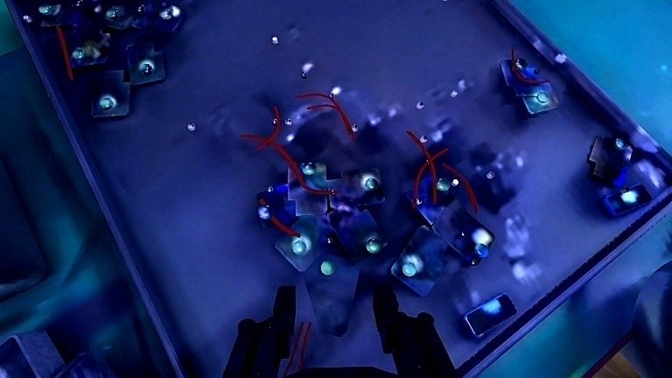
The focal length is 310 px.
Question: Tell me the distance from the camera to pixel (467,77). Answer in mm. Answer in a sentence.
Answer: The distance between the camera and pixel (467,77) comes out to 232 mm.

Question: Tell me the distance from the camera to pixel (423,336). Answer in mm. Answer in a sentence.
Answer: The distance between the camera and pixel (423,336) comes out to 134 mm.

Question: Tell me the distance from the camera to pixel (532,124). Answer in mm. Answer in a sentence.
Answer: The distance between the camera and pixel (532,124) comes out to 222 mm.

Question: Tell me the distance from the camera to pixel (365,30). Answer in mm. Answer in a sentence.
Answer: The distance between the camera and pixel (365,30) comes out to 242 mm.

